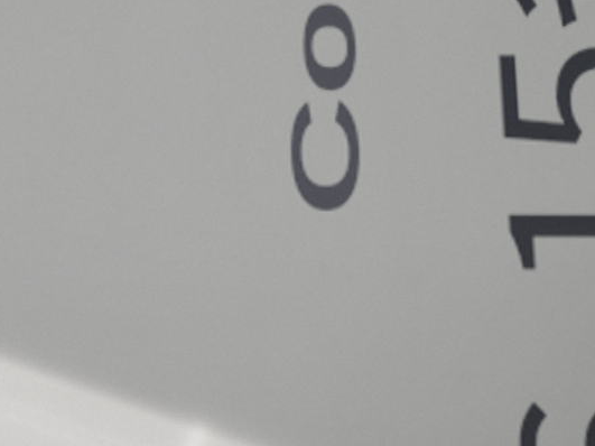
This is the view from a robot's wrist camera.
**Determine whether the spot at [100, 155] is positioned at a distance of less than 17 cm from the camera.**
Yes

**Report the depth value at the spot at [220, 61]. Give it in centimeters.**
9.8

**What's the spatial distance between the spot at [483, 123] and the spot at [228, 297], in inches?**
0.7

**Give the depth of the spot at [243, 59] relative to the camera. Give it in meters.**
0.099

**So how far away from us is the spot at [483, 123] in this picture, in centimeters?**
9.8

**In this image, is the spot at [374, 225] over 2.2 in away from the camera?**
Yes

